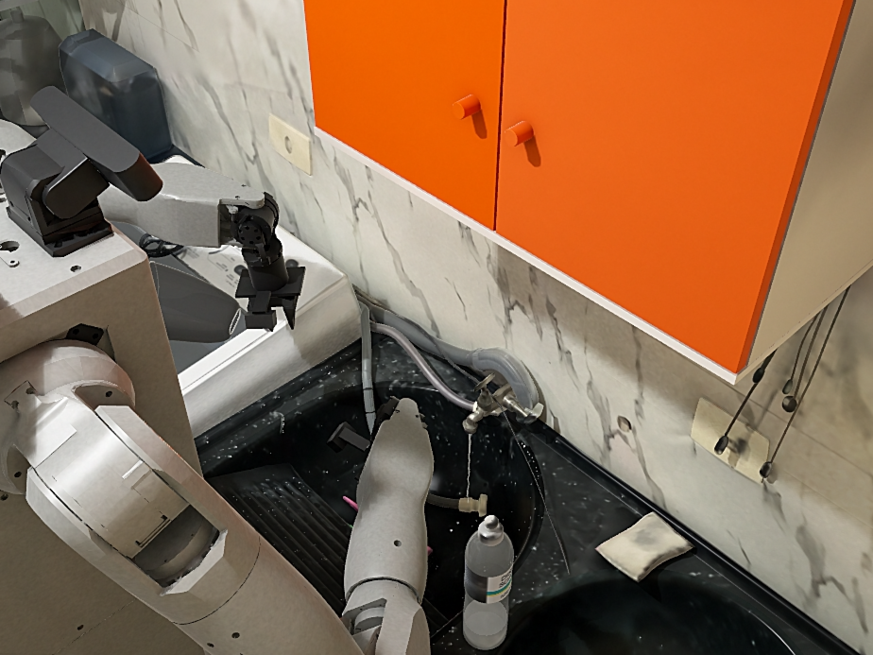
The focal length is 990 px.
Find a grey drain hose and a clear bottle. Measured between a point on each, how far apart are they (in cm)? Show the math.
Grey drain hose: at (510, 361), depth ~ 163.3 cm
Clear bottle: at (487, 570), depth ~ 127.2 cm
Gap across the image ~ 26.3 cm
Depth gap = 163.3 - 127.2 = 36.1 cm
Total distance = sqrt(gap across the image**2 + depth gap**2) = sqrt(26.3**2 + 36.1**2) = 44.7 cm
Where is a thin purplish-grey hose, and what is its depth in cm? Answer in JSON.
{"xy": [408, 349], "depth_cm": 176.8}
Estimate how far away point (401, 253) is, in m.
1.774
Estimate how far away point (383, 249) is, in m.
1.809
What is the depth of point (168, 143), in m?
2.206
